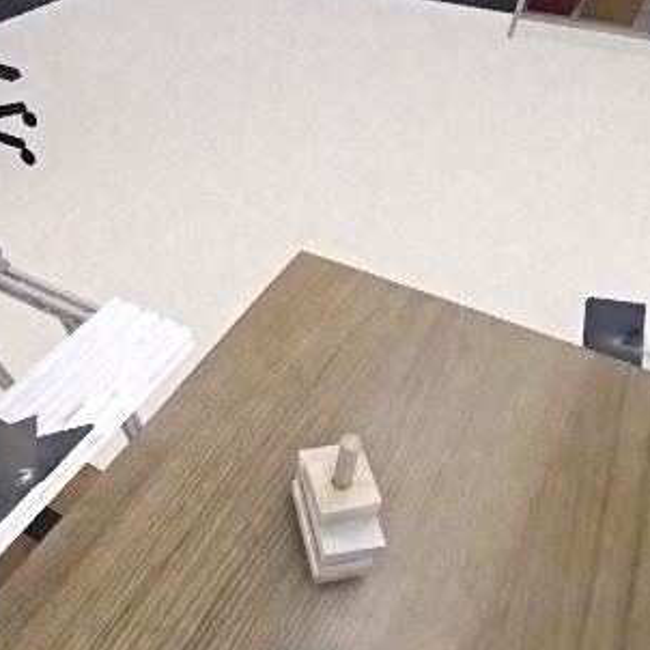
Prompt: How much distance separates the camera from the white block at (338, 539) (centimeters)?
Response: 18.4 cm.

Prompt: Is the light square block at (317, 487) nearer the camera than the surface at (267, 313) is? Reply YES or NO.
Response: YES.

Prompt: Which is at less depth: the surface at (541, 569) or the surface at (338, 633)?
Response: The surface at (338, 633).

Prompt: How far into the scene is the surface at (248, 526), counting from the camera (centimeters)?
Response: 22.8 cm.

